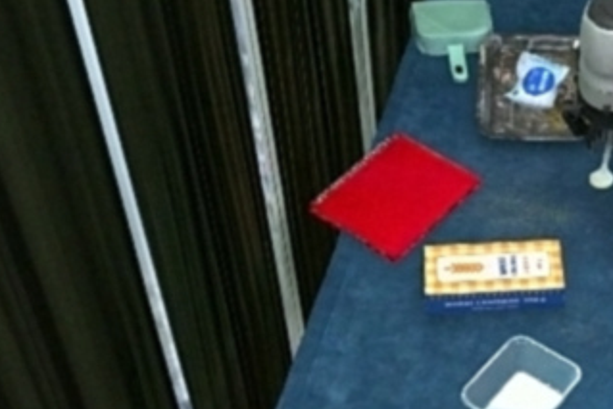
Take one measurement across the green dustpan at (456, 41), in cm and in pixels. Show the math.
Actual span: about 11.6 cm
Endpoints: (415, 41), (482, 41)
Apparent span = 482 - 415 = 67 px
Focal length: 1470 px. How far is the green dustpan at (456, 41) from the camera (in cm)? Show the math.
Distance from the camera = focal length * actual span / apparent span = 1470 * 11.6 / 67 = 254.5 cm
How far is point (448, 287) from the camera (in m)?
2.143
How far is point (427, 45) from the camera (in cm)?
253.0
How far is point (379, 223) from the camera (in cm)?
227.9
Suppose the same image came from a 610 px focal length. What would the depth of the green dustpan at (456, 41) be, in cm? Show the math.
Distance from the camera = focal length * actual span / apparent span = 610 * 11.6 / 67 = 105.6 cm
